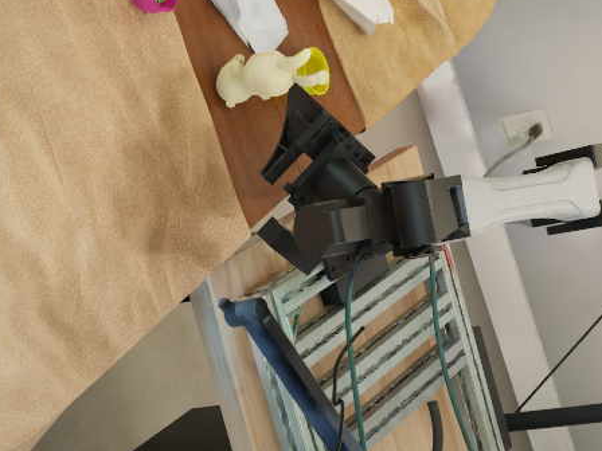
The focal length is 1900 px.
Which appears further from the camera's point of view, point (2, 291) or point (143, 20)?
point (143, 20)

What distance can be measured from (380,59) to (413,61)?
0.09 meters

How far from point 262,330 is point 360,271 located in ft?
1.87

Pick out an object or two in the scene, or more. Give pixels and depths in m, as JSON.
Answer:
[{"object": "white crumpled paper", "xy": [238, 0], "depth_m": 2.261}, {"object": "cream bunny figurine", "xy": [268, 73], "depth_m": 2.160}]

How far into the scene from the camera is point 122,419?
3.18m

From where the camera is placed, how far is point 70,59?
1979mm

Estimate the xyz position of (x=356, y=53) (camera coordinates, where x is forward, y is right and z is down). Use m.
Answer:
(2.498, 0.073, -0.227)

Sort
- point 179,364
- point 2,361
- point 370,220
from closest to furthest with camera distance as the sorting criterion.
point 2,361 → point 370,220 → point 179,364

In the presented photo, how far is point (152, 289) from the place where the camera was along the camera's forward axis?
2.04m

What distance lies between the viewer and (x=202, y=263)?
2125 mm

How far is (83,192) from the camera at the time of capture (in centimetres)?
196.4

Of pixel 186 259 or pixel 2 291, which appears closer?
pixel 2 291

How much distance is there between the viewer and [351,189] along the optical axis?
6.678 feet

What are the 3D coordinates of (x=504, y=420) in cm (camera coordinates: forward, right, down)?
(275.3, 29.5, 28.4)

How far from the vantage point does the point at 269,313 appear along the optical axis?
190.6cm

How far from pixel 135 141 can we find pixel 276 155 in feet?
0.50

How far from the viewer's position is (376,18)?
2.47m

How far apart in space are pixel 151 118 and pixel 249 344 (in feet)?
1.08
